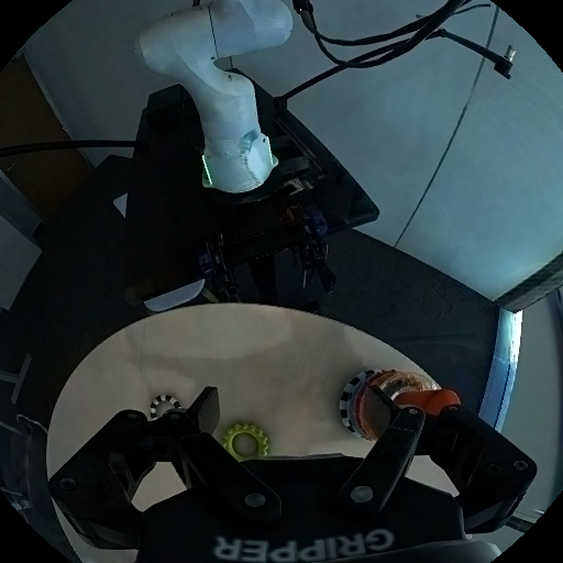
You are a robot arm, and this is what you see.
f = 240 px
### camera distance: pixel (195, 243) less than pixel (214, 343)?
nope

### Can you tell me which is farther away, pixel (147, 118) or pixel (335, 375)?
pixel (147, 118)

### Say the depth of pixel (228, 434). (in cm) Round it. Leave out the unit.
30

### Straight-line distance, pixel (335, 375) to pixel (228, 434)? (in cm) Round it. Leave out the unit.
18

